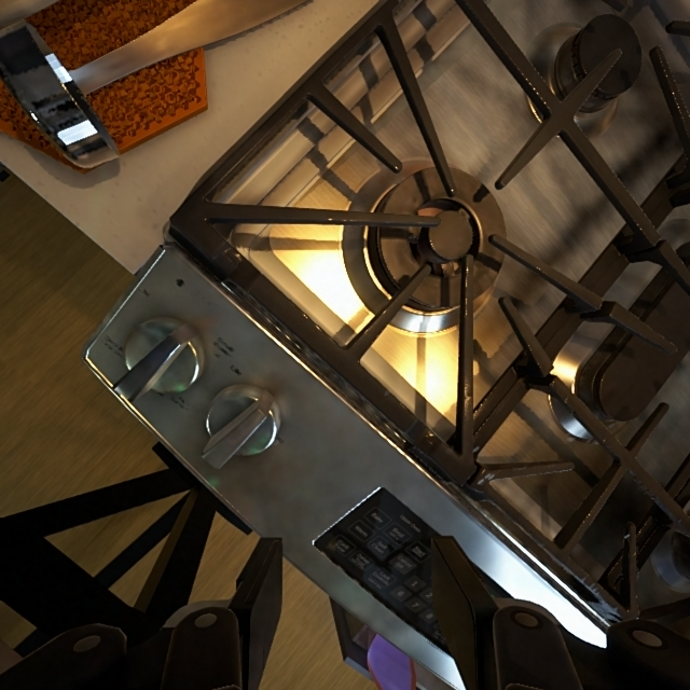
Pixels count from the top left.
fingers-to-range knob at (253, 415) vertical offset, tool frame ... Up by 3.8 centimetres
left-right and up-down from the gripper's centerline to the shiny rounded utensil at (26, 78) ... Left by 15.9 centimetres; up by 20.7 centimetres
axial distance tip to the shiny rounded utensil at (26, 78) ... 3.8 centimetres
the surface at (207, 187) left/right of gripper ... Left
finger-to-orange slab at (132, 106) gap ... 30.6 centimetres
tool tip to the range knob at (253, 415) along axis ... 10.8 centimetres
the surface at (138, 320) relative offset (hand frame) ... Left by 14.4 centimetres; up by 10.1 centimetres; forward by 11.8 centimetres
